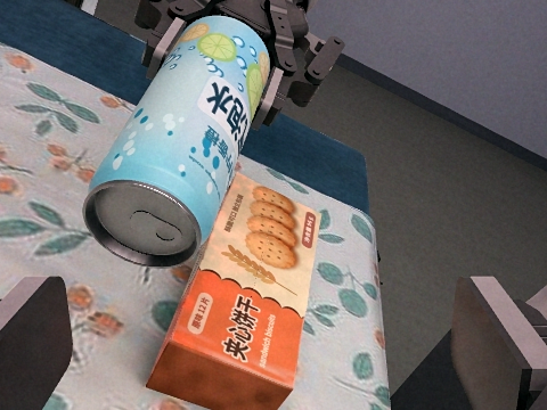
estimated depth of the light blue drink can located at column 141, row 194: 24 centimetres
closer: the spot at pixel column 388, row 400 or the spot at pixel column 87, row 48: the spot at pixel column 388, row 400
straight-line distance the spot at pixel column 30, row 177 to the light blue drink can located at column 141, row 194: 29 centimetres
